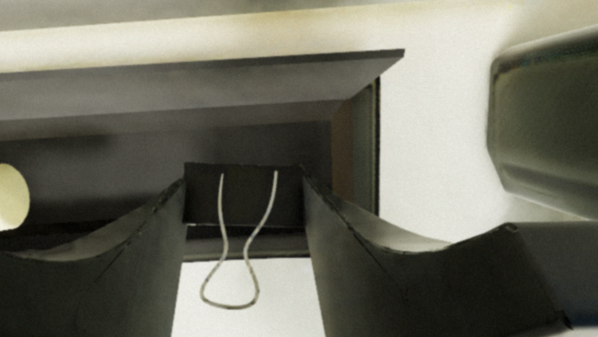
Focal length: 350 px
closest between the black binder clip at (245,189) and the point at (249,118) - the black binder clip at (245,189)
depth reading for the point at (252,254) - 23.3 centimetres
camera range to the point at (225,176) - 14.6 centimetres
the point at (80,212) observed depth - 27.0 centimetres
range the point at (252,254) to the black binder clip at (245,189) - 10.2 centimetres
